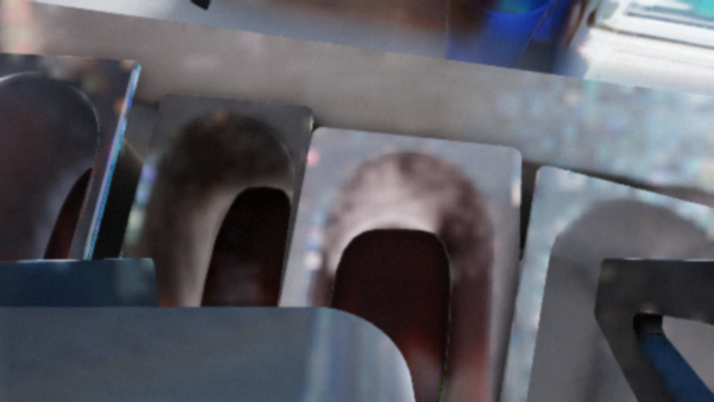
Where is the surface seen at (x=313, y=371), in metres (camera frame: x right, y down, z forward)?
(-0.002, 0.008, 0.022)

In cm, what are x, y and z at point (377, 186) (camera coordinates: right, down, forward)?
(1.1, -0.8, 27.1)

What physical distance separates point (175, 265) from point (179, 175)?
0.05 meters

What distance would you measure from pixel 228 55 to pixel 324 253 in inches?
4.93

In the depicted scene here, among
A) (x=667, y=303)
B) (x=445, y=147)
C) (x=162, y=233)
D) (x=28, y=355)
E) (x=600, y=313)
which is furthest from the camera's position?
(x=162, y=233)

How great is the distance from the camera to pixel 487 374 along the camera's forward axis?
0.21 metres

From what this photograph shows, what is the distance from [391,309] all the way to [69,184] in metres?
0.23

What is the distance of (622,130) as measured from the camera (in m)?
0.25

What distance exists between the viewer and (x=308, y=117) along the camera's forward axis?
0.25 metres

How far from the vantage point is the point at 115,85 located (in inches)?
9.64

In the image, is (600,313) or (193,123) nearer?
(600,313)

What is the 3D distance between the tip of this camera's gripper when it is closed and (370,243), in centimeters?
18.9

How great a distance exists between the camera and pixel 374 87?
26.3 centimetres

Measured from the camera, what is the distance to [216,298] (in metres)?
0.29

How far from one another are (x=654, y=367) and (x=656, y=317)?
10 millimetres

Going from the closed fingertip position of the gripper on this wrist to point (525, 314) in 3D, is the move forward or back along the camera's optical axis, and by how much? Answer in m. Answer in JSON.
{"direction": "forward", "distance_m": 0.099}

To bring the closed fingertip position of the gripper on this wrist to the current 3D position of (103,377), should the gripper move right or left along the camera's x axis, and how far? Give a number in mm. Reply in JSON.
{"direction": "left", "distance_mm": 17}

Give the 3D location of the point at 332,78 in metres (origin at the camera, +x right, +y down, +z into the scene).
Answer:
(-0.013, -0.067, 0.266)

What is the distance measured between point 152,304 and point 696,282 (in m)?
0.10

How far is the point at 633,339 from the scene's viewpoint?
0.309ft

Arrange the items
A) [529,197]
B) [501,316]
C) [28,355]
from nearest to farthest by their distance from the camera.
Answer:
1. [28,355]
2. [501,316]
3. [529,197]

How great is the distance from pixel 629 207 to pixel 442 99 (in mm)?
106

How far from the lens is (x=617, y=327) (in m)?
0.10

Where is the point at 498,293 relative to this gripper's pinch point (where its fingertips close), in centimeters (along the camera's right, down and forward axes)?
(5.9, 2.3, 10.9)

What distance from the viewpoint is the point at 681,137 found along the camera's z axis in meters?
0.25

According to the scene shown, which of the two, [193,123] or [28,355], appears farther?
[193,123]

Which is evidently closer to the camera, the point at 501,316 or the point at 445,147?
the point at 501,316
